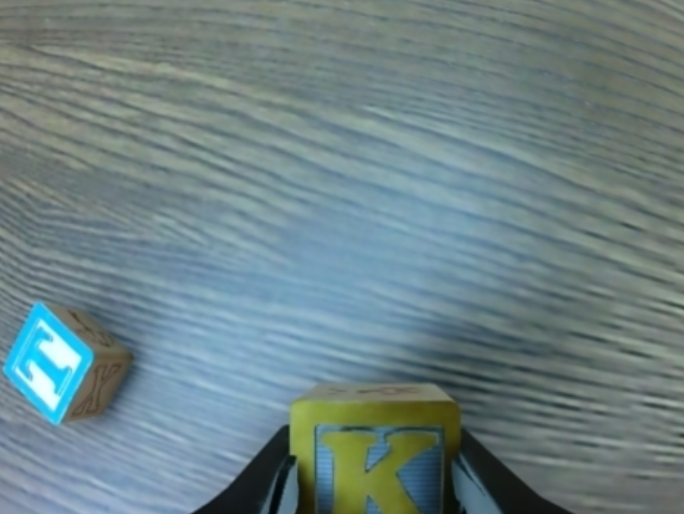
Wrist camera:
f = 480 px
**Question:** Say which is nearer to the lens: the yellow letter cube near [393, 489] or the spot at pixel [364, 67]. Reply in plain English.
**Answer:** From the camera's viewpoint, the closer of the yellow letter cube near [393, 489] and the spot at pixel [364, 67] is the yellow letter cube near [393, 489].

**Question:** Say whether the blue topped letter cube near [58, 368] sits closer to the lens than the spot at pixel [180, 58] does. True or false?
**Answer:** true

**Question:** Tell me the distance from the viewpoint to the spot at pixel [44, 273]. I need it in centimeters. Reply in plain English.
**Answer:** In camera coordinates, the spot at pixel [44, 273] has a depth of 17.3 centimeters.

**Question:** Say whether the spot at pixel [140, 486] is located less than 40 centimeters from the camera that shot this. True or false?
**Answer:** true

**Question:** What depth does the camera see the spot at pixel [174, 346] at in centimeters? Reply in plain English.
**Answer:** From where the picture was taken, the spot at pixel [174, 346] is about 16.5 centimeters away.

